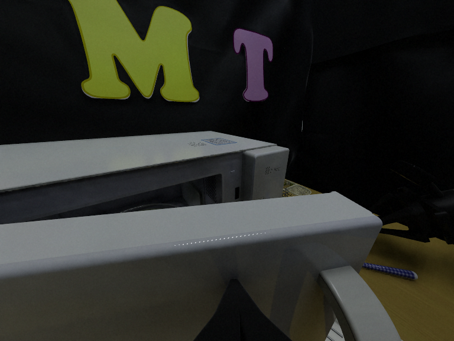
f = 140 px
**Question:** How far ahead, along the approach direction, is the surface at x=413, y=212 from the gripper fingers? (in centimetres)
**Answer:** Something like 18.3 centimetres.

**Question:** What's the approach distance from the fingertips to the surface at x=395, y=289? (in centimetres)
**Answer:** Roughly 19.6 centimetres ahead of the tips.

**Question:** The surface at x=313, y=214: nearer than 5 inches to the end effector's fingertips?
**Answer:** yes

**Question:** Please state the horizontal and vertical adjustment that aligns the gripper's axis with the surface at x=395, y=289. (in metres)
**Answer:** Go 0.312 metres right and 0.157 metres down.

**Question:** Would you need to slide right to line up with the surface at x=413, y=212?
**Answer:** yes

